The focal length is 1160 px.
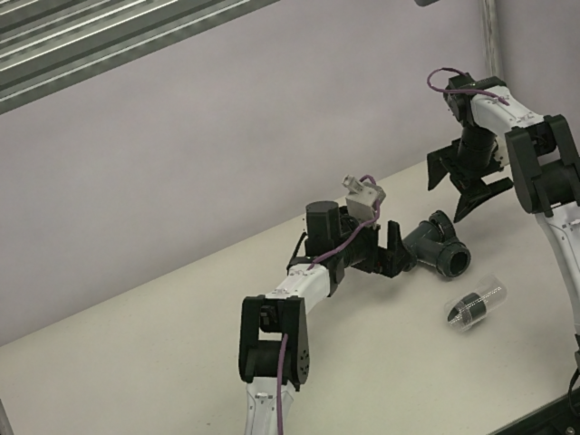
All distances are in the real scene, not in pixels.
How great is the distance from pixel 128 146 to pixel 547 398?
0.859 meters

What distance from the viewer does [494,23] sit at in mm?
2285

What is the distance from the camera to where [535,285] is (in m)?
2.049

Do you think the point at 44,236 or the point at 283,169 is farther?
the point at 283,169

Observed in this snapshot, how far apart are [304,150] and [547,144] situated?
2.107 feet

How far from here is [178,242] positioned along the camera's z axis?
7.384ft

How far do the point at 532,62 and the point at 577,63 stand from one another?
16.4cm

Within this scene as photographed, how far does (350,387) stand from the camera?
194.4 centimetres

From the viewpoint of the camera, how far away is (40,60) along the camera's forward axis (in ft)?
2.442

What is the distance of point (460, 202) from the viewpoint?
202.9 centimetres

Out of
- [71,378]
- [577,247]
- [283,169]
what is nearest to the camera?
[577,247]

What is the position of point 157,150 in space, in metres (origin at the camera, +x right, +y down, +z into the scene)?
(-0.245, -0.123, 2.132)

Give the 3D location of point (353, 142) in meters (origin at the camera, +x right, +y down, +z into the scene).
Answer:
(0.127, -0.149, 2.308)

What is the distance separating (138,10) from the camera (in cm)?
76.4

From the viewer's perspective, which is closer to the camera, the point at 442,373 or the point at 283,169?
the point at 442,373

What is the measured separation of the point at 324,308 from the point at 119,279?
0.416 metres

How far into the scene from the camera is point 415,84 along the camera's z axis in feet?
7.546

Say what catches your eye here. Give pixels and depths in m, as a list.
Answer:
- union nut (447, 253): 2.071 m
